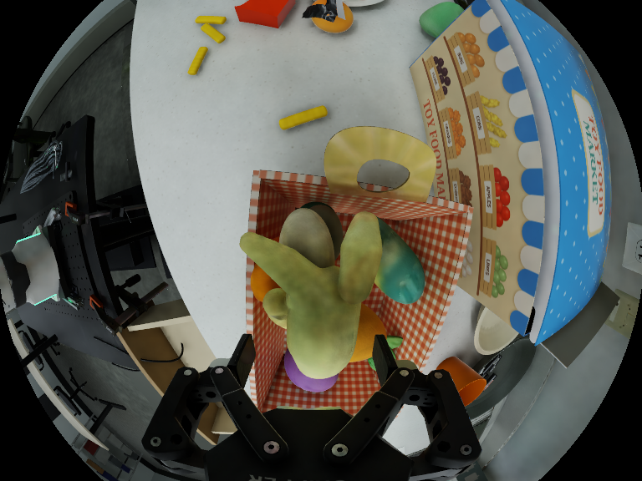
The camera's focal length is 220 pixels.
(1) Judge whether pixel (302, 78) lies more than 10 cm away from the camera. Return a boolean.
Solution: true
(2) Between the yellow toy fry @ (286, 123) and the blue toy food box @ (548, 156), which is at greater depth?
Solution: The yellow toy fry is the more distant one.
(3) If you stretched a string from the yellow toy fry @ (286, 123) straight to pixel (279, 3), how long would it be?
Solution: roughly 17.8 cm
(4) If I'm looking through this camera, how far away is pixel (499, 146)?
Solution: About 12.7 cm from the camera.
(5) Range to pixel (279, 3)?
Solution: 16.2 cm from the camera.
